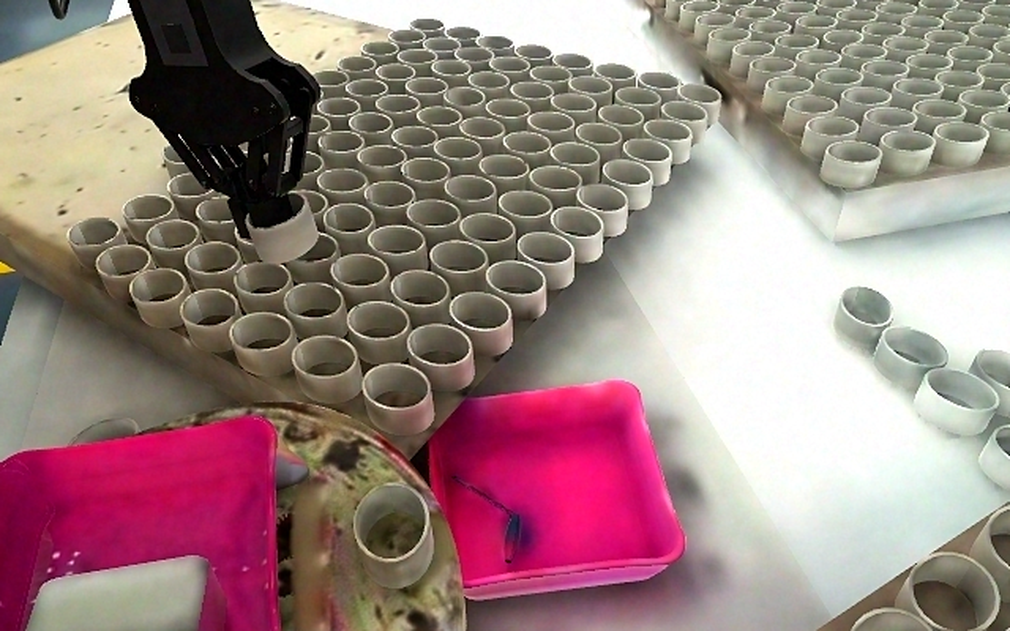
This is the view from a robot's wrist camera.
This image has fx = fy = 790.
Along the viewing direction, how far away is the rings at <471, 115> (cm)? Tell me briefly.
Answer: The rings at <471, 115> is at a depth of 57.2 centimetres.
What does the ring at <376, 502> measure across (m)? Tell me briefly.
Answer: The estimated width of the ring at <376, 502> is 0.027 metres.
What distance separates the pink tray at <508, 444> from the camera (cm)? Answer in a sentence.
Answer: The distance from the camera to the pink tray at <508, 444> is 39.7 centimetres.
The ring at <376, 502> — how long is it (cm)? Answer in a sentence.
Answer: At full length, the ring at <376, 502> measures close to 3.8 centimetres.
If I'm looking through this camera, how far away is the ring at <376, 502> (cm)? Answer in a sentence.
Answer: Looking through the camera, the ring at <376, 502> is about 30.2 centimetres away.
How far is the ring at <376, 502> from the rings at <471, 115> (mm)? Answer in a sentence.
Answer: The actual distance between the ring at <376, 502> and the rings at <471, 115> is close to 347 millimetres.
